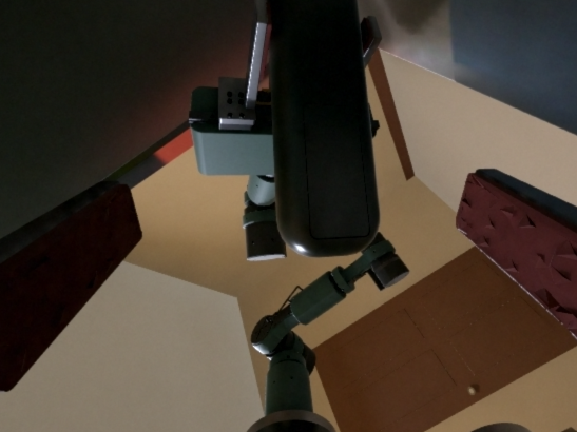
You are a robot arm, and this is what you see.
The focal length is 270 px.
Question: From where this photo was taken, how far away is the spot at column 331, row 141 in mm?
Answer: 121 mm.

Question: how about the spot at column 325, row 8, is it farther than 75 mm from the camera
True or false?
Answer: True.

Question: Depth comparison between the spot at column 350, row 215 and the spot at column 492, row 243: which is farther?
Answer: The spot at column 350, row 215.

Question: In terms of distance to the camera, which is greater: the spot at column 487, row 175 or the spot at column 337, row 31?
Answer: The spot at column 337, row 31.

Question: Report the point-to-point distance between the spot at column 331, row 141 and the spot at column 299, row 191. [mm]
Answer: 29 mm.

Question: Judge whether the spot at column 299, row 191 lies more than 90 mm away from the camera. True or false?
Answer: True.

